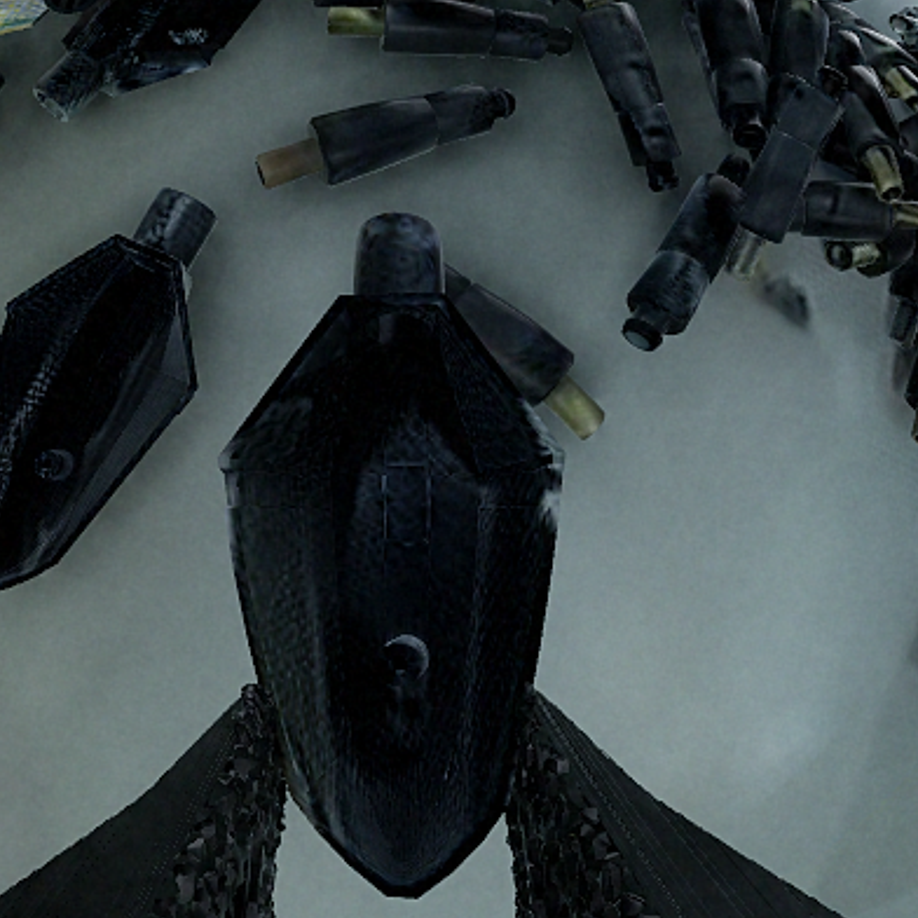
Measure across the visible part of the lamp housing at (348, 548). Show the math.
Real size: about 4.6 cm
Opposite edges: (227, 532), (552, 575)
Apparent size = sqrt((552 - 227)^2 + (575 - 532)^2) = 328 px
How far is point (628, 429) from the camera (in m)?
0.17
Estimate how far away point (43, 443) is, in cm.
14.4
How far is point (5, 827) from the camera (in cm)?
14.4
